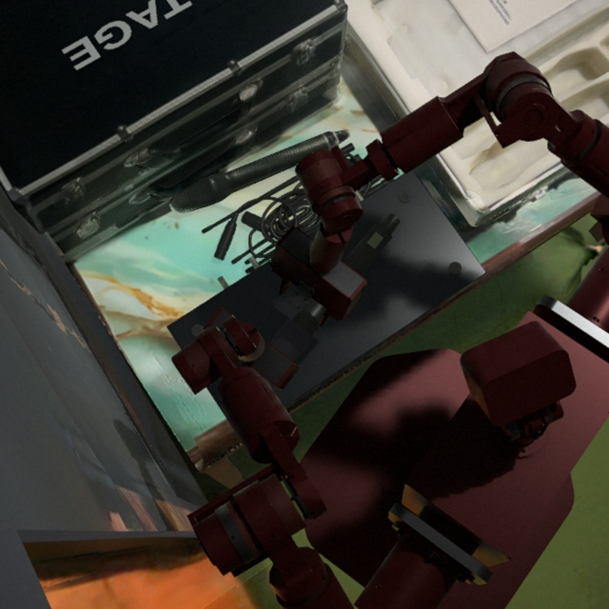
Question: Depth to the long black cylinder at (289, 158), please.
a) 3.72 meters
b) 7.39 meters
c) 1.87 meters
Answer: c) 1.87 meters

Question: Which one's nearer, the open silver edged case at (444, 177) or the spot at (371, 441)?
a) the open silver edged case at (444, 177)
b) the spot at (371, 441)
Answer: a) the open silver edged case at (444, 177)

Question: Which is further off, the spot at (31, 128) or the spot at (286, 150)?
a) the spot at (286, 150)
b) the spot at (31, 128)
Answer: a) the spot at (286, 150)

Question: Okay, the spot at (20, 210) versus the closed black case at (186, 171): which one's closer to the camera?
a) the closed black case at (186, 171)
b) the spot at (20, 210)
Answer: b) the spot at (20, 210)

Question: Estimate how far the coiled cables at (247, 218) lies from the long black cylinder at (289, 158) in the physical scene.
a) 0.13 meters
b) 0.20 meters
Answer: a) 0.13 meters

